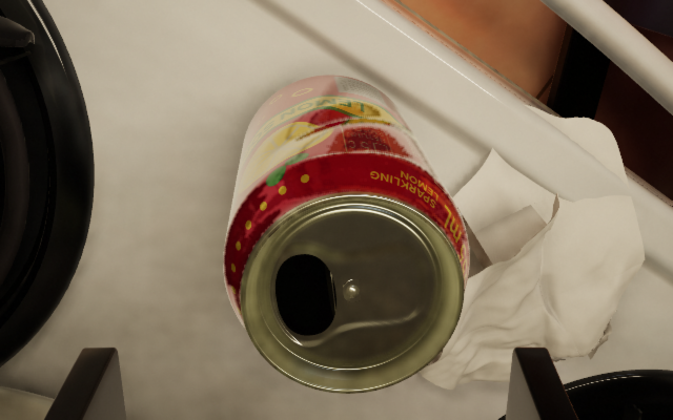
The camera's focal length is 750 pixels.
Question: depth of the surface at (428, 236)
Answer: The camera is 18.6 cm from the surface at (428, 236).

Question: Which one is more distant from the lens: the surface at (93, 389) or the surface at (141, 196)?
Answer: The surface at (141, 196) is farther.

Question: What's the z-distance of the red can located at (337, 253) from the camera?
Answer: Looks like 18.5 cm.

